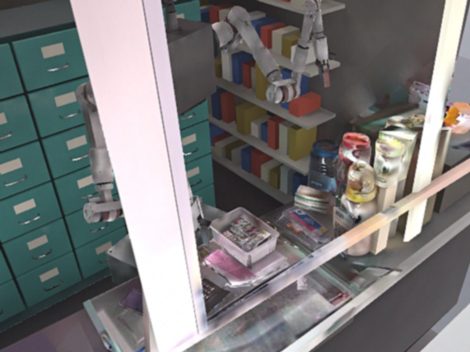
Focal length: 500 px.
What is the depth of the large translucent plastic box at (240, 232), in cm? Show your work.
True span ≈ 23.4 cm
Edge pixels: (220, 216), (267, 254)
Apparent span = √((267 - 220)² + (254 - 216)²) = 60 px
Distance from the camera = focal length × true span / apparent span = 500 × 23.4 / 60 = 195.0 cm
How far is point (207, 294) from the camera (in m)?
1.683
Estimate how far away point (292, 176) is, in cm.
308.2
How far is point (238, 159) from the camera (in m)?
3.365
